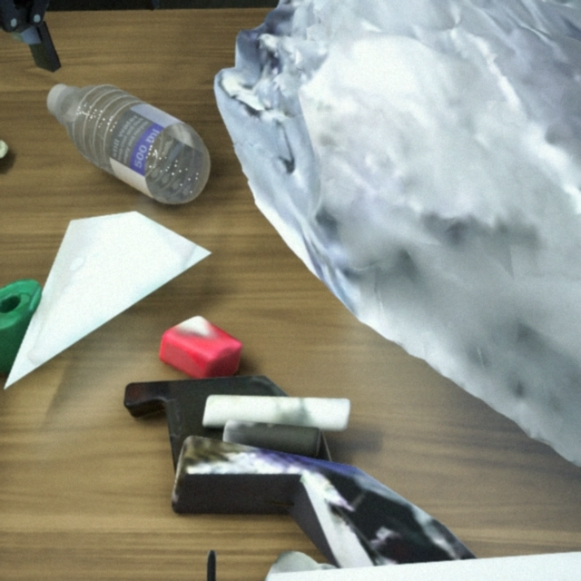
Query: Is the point at (81, 326) less than 250 centimetres from the camera?
Options: Yes | No
Result: Yes
Query: Is the pink eraser at (191, 347) less than 80 centimetres from the camera?
Options: No | Yes
Result: No
Query: Is the clear plastic bottle at (134, 157) less than 90 centimetres from the camera?
Options: No | Yes
Result: No
Query: Is the patterned packet at (361, 507) less than 73 centimetres from the camera?
Options: No | Yes
Result: No
Query: Is the folded white paper at (96, 265) less than 50 centimetres from the camera?
Options: Yes | No
Result: No
